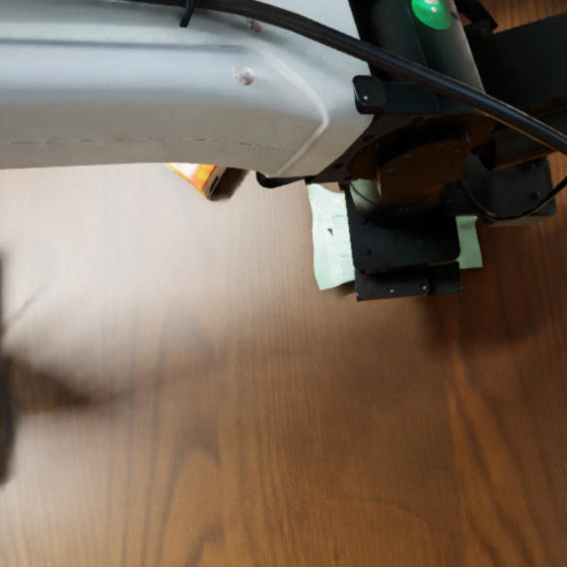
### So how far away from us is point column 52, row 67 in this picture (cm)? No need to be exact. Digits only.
16

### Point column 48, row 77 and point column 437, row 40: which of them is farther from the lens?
point column 437, row 40

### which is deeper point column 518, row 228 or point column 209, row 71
point column 518, row 228

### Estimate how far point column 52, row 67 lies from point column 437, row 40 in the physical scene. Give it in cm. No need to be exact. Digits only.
13

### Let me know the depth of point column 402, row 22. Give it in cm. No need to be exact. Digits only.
22

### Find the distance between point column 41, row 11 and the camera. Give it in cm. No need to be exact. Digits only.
16

